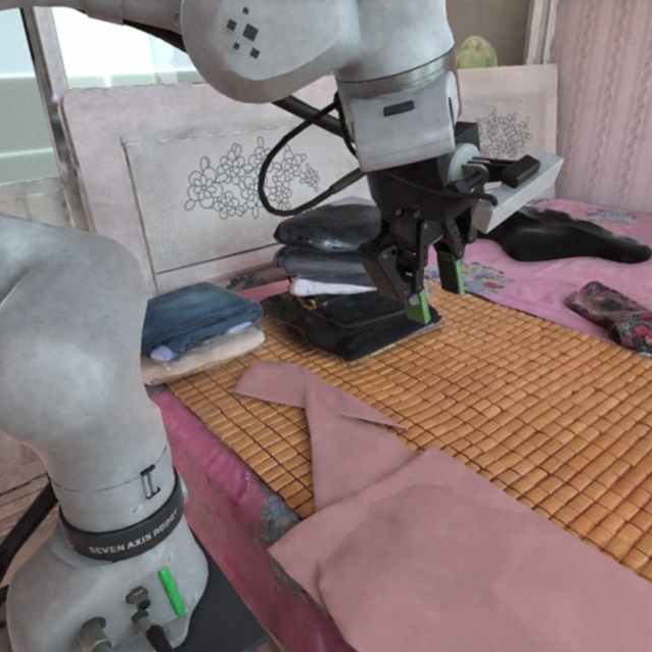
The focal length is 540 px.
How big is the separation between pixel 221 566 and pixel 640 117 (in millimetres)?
1976

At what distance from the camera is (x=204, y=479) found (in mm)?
847

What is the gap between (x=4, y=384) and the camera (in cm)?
34.6

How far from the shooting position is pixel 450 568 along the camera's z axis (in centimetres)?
59.9

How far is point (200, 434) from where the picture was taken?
882mm

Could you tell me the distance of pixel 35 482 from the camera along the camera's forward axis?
1378 mm

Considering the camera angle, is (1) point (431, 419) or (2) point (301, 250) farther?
(2) point (301, 250)

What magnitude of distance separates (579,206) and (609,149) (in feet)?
0.736

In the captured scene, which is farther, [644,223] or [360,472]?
[644,223]

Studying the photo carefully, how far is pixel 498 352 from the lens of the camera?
1078mm

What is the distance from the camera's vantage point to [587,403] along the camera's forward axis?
0.914 metres

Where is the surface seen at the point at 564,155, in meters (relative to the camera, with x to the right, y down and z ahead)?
(0.952, -0.679, 2.136)

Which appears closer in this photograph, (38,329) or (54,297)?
(38,329)

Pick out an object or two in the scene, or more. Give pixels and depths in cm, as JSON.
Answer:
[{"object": "dark floral garment", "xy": [619, 318], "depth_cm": 115.2}, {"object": "crumpled black garment", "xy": [526, 241], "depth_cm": 156.5}, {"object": "folded blue jeans", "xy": [197, 313], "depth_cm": 107.7}, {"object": "pink garment", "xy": [376, 514], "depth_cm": 68.4}]

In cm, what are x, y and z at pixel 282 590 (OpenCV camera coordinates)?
(-5.9, 35.7, 72.4)

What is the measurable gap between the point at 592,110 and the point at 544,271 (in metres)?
0.923

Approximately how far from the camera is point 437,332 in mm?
1160

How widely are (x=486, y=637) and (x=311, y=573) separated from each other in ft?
0.647
